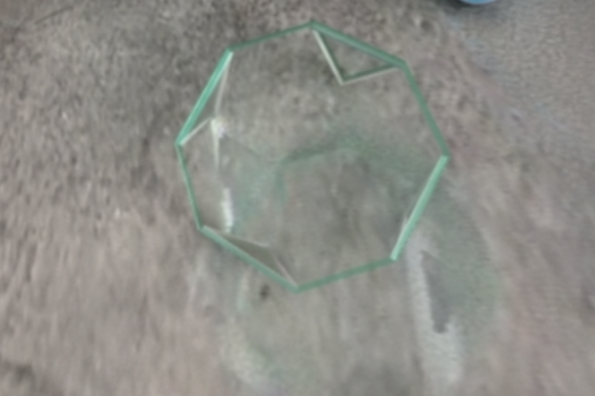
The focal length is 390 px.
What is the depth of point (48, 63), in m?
0.324
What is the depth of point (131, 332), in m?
0.262
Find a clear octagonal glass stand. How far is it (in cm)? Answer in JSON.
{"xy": [297, 114], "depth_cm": 23.8}
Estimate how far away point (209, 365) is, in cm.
24.9
